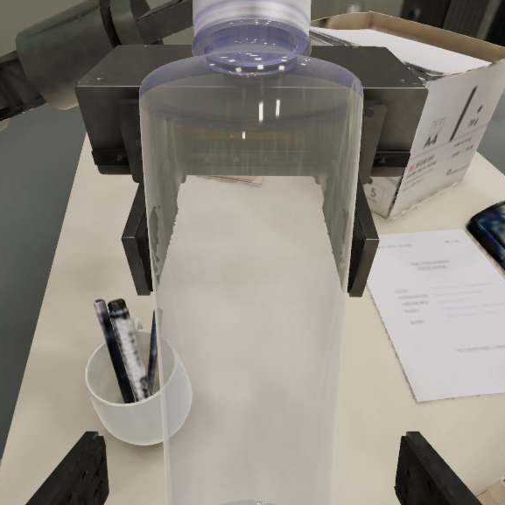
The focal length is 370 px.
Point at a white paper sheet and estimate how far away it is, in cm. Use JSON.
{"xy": [414, 294], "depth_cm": 53.3}
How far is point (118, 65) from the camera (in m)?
0.195
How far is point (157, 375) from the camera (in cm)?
42.9
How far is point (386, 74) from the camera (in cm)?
18.5
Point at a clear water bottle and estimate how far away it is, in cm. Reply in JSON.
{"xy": [240, 134], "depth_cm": 8.1}
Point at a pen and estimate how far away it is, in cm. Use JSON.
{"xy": [127, 338], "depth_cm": 34.6}
